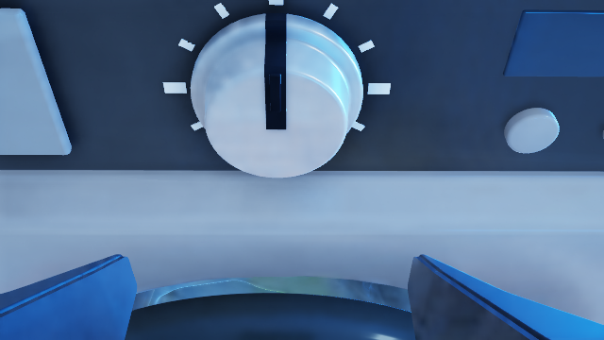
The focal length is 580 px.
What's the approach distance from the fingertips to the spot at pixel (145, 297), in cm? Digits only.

14

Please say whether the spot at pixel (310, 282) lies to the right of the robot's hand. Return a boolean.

True

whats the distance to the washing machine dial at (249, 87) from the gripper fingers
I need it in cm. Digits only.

5

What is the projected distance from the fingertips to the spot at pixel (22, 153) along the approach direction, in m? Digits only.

0.06

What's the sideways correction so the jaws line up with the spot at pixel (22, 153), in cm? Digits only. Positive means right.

-8

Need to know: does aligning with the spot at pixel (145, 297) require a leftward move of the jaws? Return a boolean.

True

